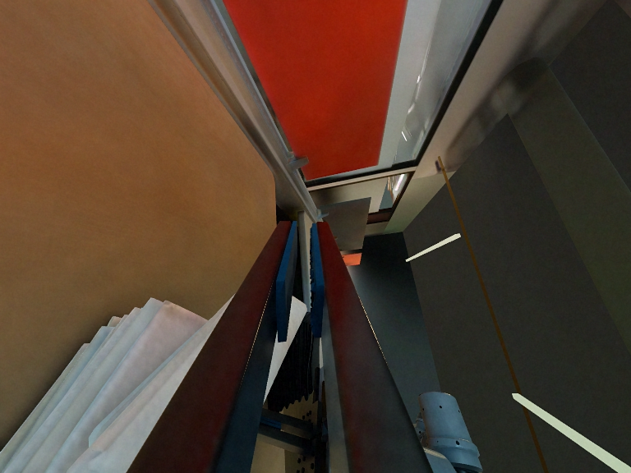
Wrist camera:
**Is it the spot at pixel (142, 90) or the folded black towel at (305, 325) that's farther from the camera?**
The folded black towel at (305, 325).

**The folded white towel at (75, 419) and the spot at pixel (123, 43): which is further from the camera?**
The spot at pixel (123, 43).

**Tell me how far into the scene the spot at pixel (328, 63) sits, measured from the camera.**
39.4 centimetres.

